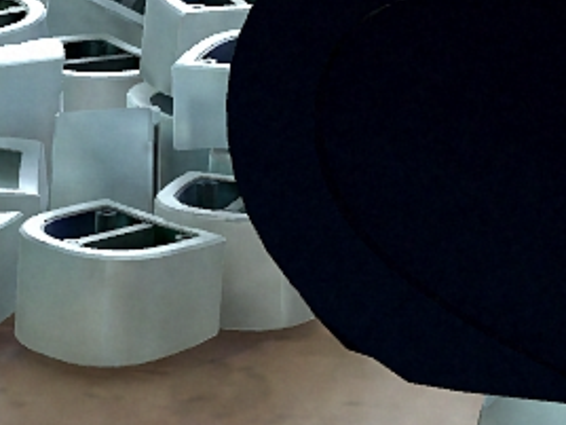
Q1. How far is the point at <349, 235> from me, looking through this camera? Answer in a sentence.
A1. The depth is 53.0 cm.

Q2. What's the distance to the point at <438, 132> from the camera position? Tell me briefly.
A2. Somewhere near 52.3 cm.

Q3. What depth does the camera see the point at <493, 176> at? Tell me briefly.
A3. Close to 52.3 cm.

Q4. is the point at <248, 237> more distant from the lens than the point at <552, 379>
A4. yes

Q5. The point at <364, 265> closer than the point at <106, 356>?
A5. yes

Q6. Estimate the real-world distance between the point at <493, 176> and the point at <552, 379>. Answer in a sentence.
A6. They're about 2.9 cm apart.

Q7. Measure the point at <106, 356> to the point at <364, 265>, straight line. Answer in a sentence.
A7. They're about 50.0 cm apart.

